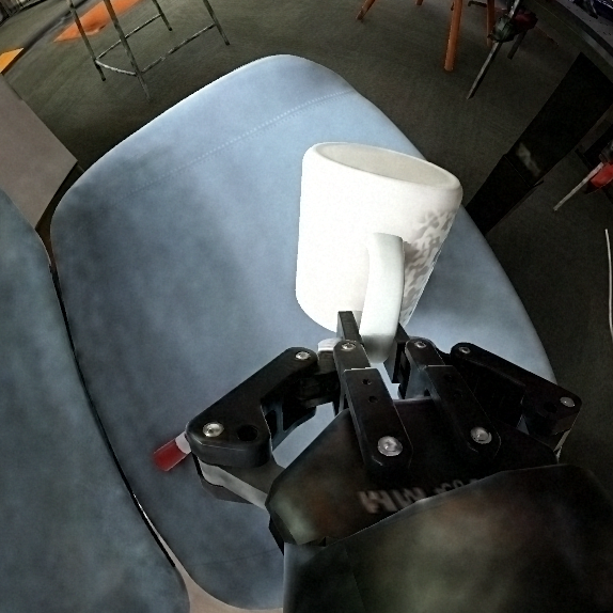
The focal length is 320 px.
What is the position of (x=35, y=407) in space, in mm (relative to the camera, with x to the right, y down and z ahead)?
(-216, 81, 186)

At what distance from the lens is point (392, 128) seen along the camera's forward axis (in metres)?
0.304

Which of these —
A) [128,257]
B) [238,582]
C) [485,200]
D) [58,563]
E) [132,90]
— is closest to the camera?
[58,563]

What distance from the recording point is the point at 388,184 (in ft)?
0.455

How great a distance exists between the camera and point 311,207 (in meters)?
0.171

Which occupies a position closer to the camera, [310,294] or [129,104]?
[310,294]

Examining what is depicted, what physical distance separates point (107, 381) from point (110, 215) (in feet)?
0.526

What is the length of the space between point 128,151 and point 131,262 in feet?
0.369

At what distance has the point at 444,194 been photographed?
14.4 cm

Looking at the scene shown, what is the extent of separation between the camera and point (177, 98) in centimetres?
107.0

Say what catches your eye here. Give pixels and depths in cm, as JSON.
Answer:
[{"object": "white mug", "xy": [355, 244], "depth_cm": 16.2}, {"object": "stool", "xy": [222, 33], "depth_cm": 107.4}]

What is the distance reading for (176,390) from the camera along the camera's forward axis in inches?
9.62

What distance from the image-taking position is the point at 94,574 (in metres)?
0.141

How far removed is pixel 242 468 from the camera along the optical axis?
0.078 metres

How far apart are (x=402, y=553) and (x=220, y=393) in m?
0.230

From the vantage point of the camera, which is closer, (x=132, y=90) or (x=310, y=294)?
(x=310, y=294)

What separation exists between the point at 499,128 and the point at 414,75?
0.425 metres

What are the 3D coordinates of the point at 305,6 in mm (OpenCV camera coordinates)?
(6, -1647, 1239)
